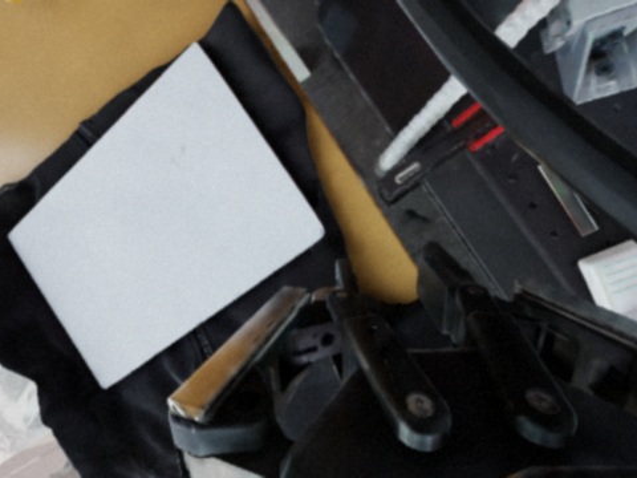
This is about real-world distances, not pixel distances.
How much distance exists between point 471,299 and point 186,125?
0.273m

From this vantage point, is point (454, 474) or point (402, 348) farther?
point (402, 348)

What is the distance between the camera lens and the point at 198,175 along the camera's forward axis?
0.293 m

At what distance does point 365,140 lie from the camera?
992mm

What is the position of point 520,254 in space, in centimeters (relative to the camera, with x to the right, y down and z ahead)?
(15.7, 1.2, 25.6)

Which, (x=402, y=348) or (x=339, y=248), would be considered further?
(x=339, y=248)

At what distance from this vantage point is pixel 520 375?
7.5 cm

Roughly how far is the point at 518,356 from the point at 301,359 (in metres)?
0.068

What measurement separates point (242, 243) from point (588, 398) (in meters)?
0.252

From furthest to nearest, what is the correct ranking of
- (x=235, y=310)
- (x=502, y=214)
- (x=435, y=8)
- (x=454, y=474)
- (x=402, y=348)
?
(x=235, y=310) → (x=502, y=214) → (x=402, y=348) → (x=454, y=474) → (x=435, y=8)

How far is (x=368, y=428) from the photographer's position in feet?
0.232

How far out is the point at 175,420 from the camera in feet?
0.235

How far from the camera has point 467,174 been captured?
25.9cm

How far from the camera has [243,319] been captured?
0.991ft

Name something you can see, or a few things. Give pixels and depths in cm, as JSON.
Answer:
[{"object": "white flat board", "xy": [202, 243], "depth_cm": 29.9}]

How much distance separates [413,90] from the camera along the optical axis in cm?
26.2

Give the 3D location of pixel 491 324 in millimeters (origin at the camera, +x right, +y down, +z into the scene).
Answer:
(50, 25, 94)

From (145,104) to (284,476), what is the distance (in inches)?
12.81
